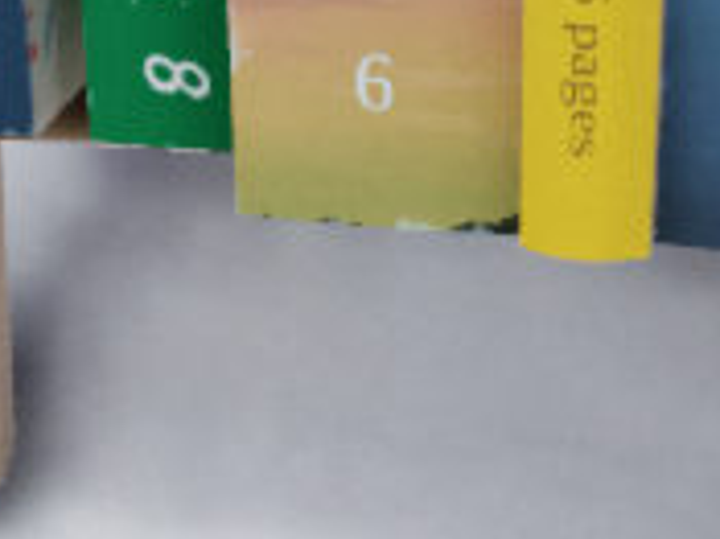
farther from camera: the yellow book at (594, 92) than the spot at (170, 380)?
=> No.
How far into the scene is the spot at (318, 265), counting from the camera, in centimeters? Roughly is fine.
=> Estimated at 34cm.
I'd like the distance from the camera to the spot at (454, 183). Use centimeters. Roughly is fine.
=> 20cm from the camera.
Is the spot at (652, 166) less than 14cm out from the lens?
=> No.
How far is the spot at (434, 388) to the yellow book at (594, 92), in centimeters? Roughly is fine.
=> roughly 15cm
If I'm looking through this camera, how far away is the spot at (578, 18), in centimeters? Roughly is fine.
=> The depth is 19cm.
